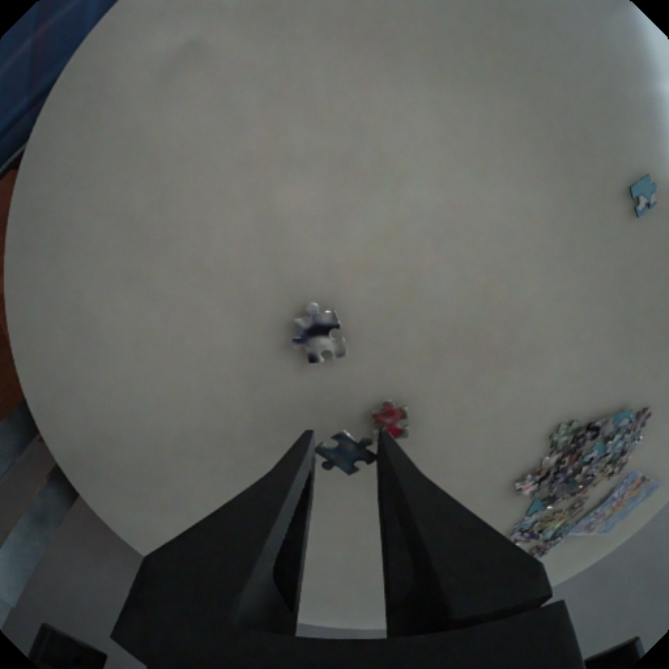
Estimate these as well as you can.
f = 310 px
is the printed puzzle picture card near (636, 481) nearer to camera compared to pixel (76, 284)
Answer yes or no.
no
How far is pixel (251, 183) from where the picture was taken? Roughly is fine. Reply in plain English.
0.09 metres.
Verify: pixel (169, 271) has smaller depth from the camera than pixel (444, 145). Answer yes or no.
no
